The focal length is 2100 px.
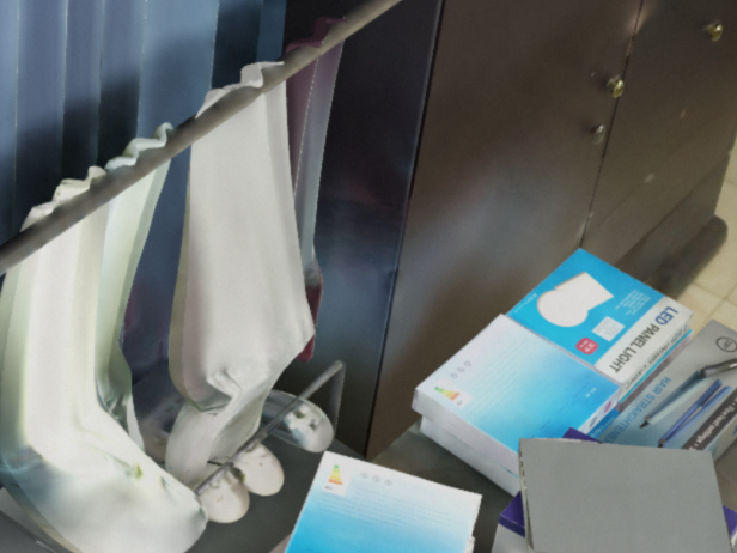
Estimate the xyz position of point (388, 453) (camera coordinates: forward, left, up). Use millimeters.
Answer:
(2437, -23, -205)

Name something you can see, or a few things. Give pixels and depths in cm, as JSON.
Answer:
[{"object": "hanging garment", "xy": [244, 259], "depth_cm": 231.7}, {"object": "blue panel light box", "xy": [505, 388], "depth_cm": 244.3}]

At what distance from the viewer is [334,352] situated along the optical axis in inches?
115.96

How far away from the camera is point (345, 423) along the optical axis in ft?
9.889

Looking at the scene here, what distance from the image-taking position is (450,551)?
6.851 feet

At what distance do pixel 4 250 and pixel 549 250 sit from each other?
1383 millimetres

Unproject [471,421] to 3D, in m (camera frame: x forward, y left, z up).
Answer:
(2.397, -0.118, -0.166)

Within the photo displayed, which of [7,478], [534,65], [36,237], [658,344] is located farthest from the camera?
[534,65]

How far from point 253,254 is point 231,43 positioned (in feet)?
1.322

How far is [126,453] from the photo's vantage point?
2.337 m

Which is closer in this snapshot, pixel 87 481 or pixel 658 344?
pixel 87 481

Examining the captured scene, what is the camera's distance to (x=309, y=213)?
250.9 centimetres

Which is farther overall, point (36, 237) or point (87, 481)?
point (87, 481)

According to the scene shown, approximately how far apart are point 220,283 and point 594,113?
965mm

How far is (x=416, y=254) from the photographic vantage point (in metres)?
2.804

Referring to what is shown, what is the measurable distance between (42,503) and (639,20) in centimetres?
125.0

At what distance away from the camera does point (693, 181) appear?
3.690 meters

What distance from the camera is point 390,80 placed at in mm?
2600
